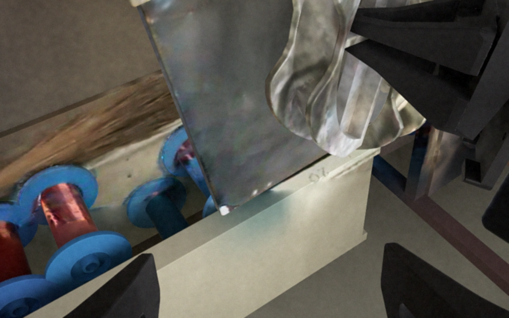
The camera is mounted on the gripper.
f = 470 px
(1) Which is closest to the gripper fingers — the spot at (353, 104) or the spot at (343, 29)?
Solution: The spot at (343, 29).
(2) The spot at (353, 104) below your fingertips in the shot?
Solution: Nope.
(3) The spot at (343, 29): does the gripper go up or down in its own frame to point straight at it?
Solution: Up.
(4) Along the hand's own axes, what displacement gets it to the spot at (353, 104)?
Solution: 62 millimeters to the right, 32 millimeters down and 187 millimeters forward.
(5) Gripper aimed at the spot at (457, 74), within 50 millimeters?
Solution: Nope.
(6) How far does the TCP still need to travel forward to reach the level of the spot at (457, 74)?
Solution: ~128 millimeters.
